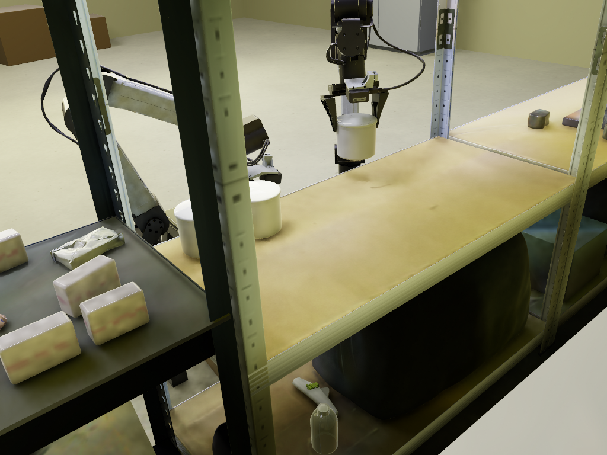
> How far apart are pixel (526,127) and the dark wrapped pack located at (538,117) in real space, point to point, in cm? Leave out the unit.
4.5
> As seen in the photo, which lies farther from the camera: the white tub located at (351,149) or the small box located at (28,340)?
white tub
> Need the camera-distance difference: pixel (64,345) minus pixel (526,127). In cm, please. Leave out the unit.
-89.8
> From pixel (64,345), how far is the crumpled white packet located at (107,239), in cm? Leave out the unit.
24.1
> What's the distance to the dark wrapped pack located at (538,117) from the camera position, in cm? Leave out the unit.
145.0
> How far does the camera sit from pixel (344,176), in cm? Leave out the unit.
126.9
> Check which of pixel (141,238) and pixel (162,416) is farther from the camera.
pixel (162,416)
